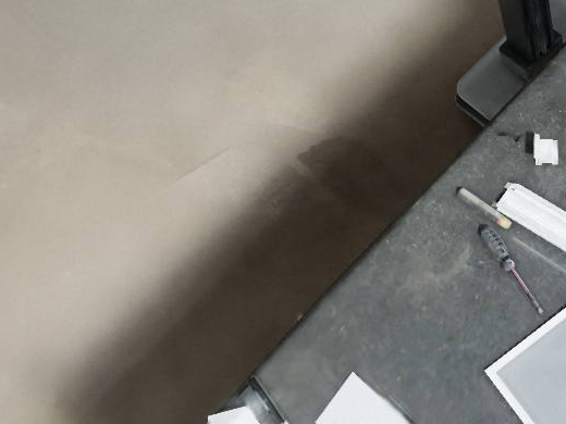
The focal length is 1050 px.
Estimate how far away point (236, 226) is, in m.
3.449
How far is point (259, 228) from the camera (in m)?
3.428
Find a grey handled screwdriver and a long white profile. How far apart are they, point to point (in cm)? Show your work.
Grey handled screwdriver: pixel (496, 244), depth ≈ 224.8 cm
Long white profile: pixel (565, 235), depth ≈ 224.3 cm
Offset in the image plane ≈ 14.7 cm
Depth offset = 224.8 - 224.3 = 0.5 cm
Total distance = √(offset in the image plane² + depth offset²) = √(14.7² + 0.5²) = 14.7 cm
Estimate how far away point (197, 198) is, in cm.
352.7
